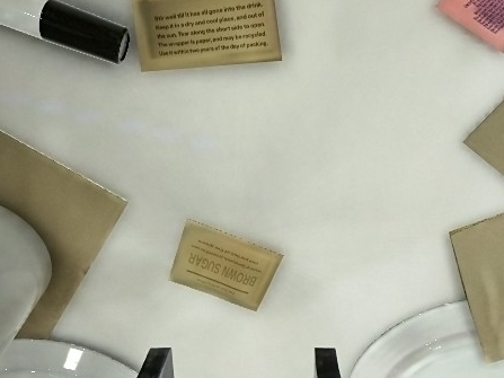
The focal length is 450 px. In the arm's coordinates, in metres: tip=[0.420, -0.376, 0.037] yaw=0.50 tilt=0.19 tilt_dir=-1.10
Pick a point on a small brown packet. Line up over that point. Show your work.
Small brown packet: at (205, 31)
Spot straight below the gripper: (256, 208)
Offset right in the picture ~ -0.022 m
Offset up in the picture ~ 0.100 m
Picture right, in the arm's axes = (cos(yaw), sin(yaw)) = (cos(0.50), sin(0.50)) = (0.878, 0.479)
Picture up, in the arm's axes = (-sin(yaw), cos(yaw)) = (-0.479, 0.878)
Move = offset right * picture right + offset up * picture up = -0.022 * (0.878, 0.479) + 0.100 * (-0.479, 0.878) = (-0.067, 0.077) m
Goal = tip + move = (0.420, -0.376) + (-0.067, 0.077) = (0.353, -0.299) m
Length of the move = sqrt((-0.067)**2 + 0.077**2) = 0.102 m
Lined up before the move (within 0.02 m)? 0.102 >= 0.02, so no
